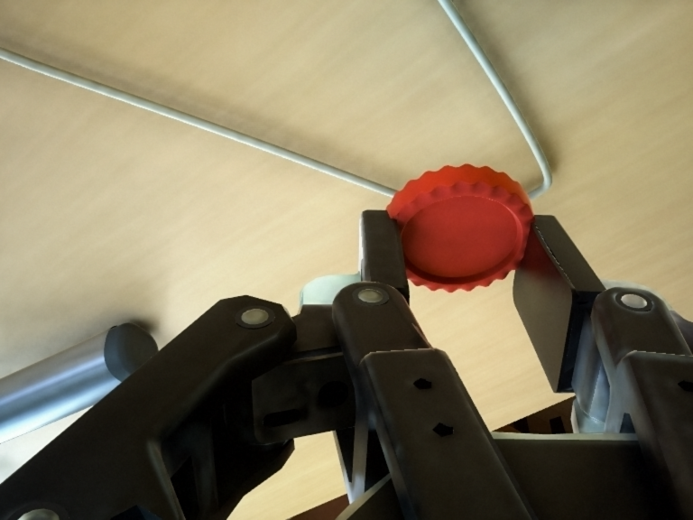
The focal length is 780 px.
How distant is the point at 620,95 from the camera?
0.600 ft

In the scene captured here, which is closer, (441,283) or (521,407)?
(441,283)

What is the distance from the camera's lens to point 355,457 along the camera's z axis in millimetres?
113

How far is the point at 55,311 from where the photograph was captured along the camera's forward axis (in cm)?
24.2

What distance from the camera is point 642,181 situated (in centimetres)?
20.7

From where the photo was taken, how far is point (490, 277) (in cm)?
17.2

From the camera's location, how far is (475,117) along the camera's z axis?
18.7 cm

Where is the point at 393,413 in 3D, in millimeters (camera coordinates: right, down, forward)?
(6, 18, 92)

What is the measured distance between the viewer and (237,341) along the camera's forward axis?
113 mm

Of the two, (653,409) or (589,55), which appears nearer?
(653,409)

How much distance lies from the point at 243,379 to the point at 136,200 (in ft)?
0.350

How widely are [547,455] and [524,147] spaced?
11.2cm

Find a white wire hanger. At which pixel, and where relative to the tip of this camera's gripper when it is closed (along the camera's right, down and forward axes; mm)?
(41, 66), offset (-87, -38, -8)

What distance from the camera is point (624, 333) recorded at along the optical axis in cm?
11.8

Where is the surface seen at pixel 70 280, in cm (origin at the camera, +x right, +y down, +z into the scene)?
(-8.1, 0.6, 23.0)

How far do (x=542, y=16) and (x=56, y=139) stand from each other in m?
0.114

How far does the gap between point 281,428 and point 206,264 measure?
112mm

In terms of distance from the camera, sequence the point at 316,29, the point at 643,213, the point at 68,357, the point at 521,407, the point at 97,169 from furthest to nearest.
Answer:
the point at 521,407, the point at 68,357, the point at 643,213, the point at 97,169, the point at 316,29
